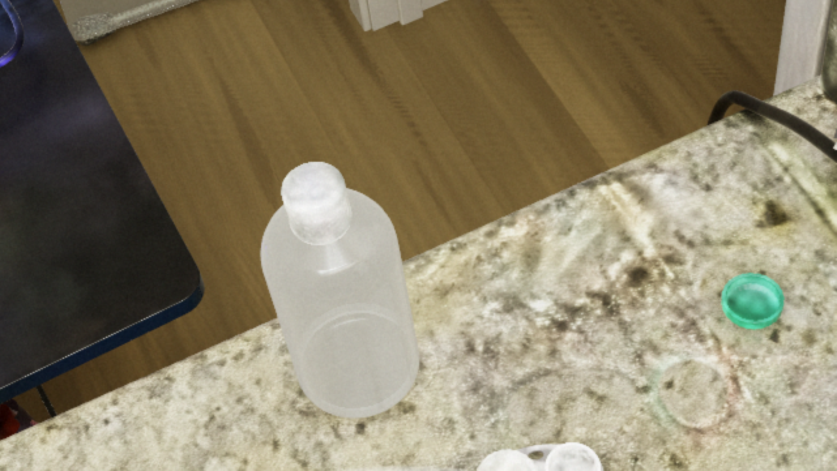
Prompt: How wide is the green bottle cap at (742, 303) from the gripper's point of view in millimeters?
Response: 31 millimeters

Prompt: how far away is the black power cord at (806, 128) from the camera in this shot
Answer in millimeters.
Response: 785 millimeters

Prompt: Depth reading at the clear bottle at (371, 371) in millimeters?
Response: 745 millimeters

